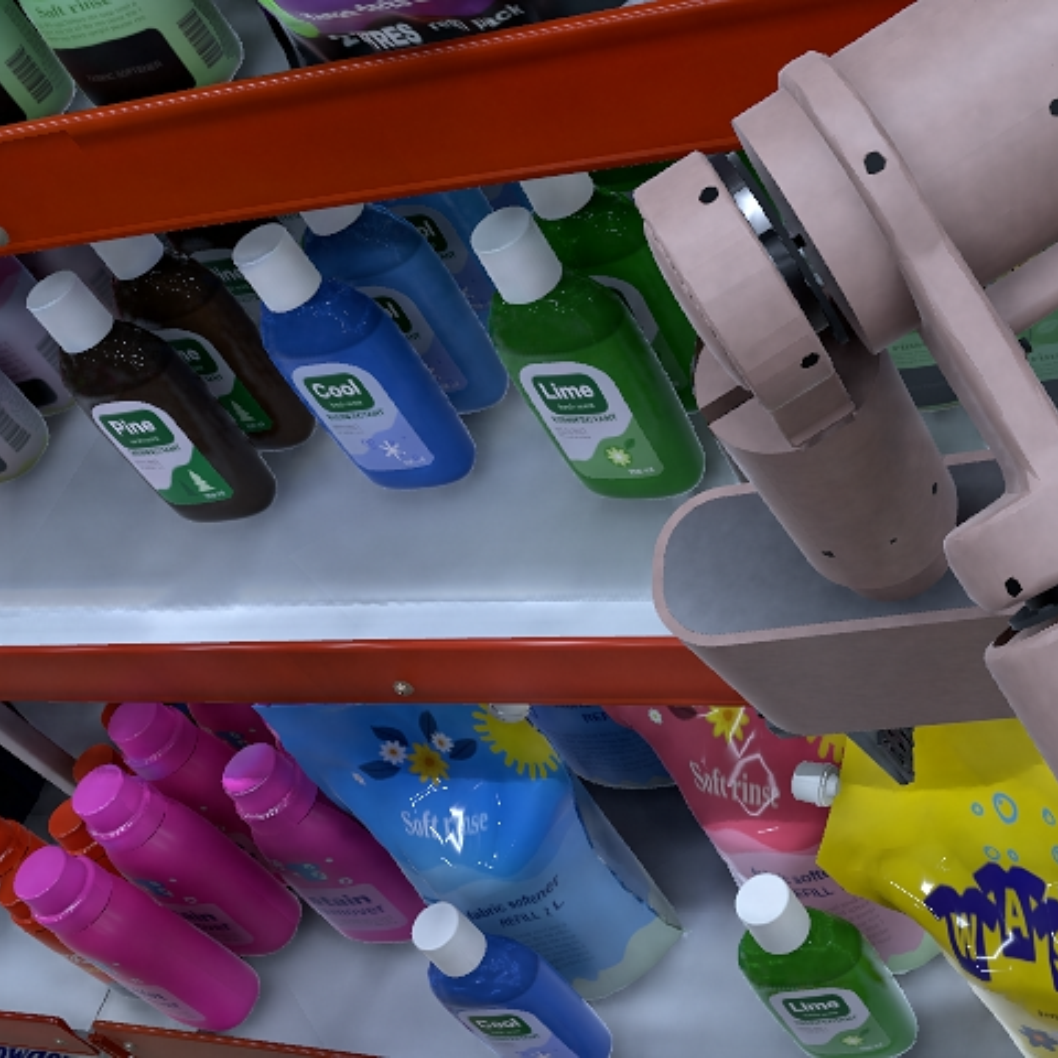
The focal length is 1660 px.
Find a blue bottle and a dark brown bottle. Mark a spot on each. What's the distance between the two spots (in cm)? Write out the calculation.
Blue bottle: pixel (362, 393), depth ≈ 86.3 cm
Dark brown bottle: pixel (206, 466), depth ≈ 93.5 cm
Gap in the image plane ≈ 10.9 cm
Depth gap = 93.5 - 86.3 = 7.2 cm
Total distance = sqrt(gap in the image plane^2 + depth gap^2) = sqrt(10.9^2 + 7.2^2) = 13.1 cm
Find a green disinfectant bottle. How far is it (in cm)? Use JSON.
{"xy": [823, 981], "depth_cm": 88.3}
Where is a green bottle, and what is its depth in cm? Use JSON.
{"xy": [587, 331], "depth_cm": 75.9}
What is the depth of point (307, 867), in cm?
108.0
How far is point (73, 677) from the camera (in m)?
0.96
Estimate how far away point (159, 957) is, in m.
1.09
